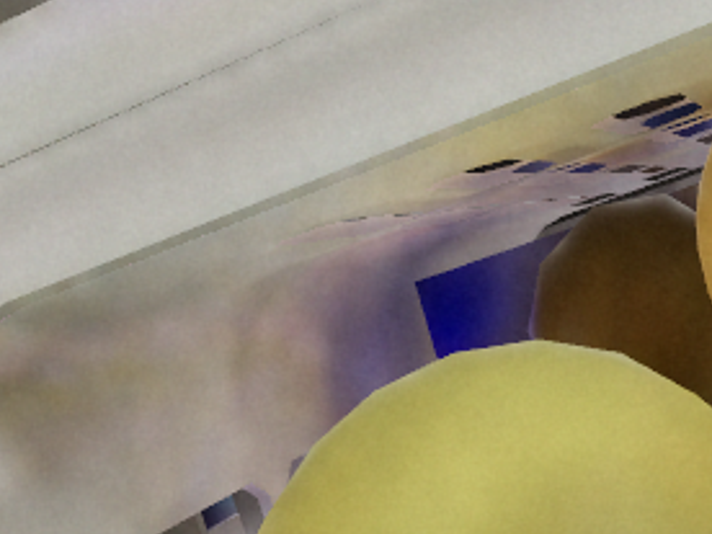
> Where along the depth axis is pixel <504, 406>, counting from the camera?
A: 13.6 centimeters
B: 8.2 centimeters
B
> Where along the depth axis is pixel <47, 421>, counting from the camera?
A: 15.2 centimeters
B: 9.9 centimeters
A
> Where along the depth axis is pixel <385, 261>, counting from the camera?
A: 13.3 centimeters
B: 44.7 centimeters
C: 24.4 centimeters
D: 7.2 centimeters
C
